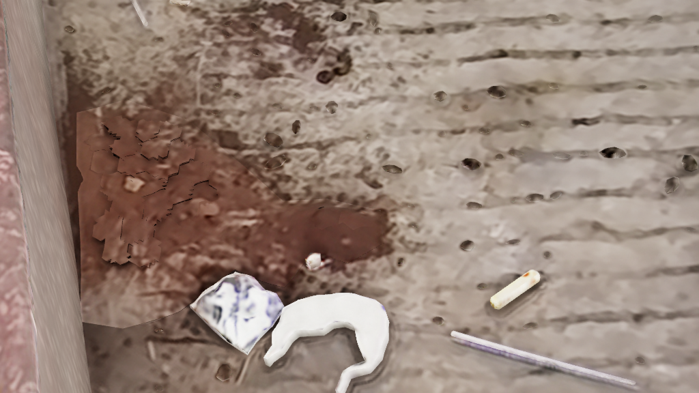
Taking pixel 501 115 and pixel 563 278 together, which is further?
pixel 501 115

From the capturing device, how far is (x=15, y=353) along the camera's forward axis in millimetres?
715

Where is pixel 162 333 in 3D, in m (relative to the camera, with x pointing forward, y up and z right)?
(0.938, -0.075, -0.103)

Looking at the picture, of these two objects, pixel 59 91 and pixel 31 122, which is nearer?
pixel 31 122

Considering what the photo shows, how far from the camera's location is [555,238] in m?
0.966

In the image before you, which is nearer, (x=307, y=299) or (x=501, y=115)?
(x=307, y=299)

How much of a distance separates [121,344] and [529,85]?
0.964ft

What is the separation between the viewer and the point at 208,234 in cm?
97.2

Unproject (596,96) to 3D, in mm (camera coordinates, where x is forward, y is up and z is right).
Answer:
(1028, 60, 148)

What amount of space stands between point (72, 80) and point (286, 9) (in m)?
0.141

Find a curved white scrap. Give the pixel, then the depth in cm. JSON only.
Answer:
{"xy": [341, 311], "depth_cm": 92.7}

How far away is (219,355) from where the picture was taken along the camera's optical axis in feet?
3.053

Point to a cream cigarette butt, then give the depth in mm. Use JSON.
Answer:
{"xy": [514, 287], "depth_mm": 938}

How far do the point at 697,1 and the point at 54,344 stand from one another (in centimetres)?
49.4

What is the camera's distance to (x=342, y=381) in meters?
0.906

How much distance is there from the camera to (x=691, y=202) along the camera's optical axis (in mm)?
981

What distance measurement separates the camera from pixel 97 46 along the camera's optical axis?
3.477 feet

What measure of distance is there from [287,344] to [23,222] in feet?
0.654

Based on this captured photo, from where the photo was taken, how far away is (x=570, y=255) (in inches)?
37.74
